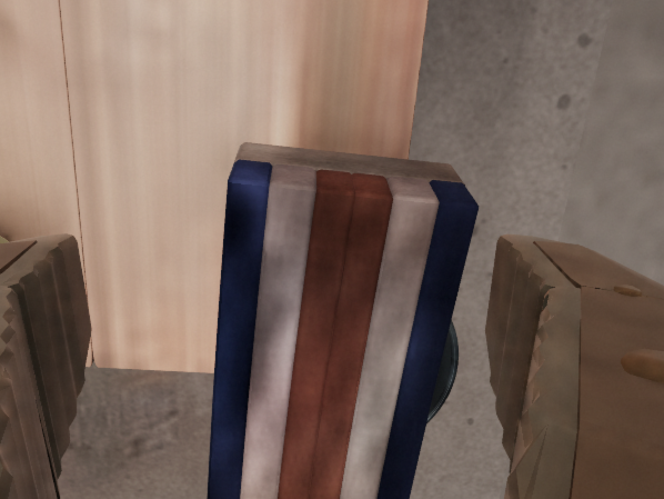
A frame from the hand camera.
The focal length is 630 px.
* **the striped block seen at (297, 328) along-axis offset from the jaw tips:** 1.0 in.
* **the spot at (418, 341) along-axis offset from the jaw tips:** 0.9 in.
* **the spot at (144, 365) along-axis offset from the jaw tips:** 6.4 in.
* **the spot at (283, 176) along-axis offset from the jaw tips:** 1.2 in.
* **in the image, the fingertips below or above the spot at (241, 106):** Below.
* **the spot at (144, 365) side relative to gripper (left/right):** Left.
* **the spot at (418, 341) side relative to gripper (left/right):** Right.
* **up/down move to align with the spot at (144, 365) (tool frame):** Down: 5.4 in.
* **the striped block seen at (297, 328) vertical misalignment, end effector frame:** Down: 1.1 in.
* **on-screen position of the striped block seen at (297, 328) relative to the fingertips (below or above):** Below.
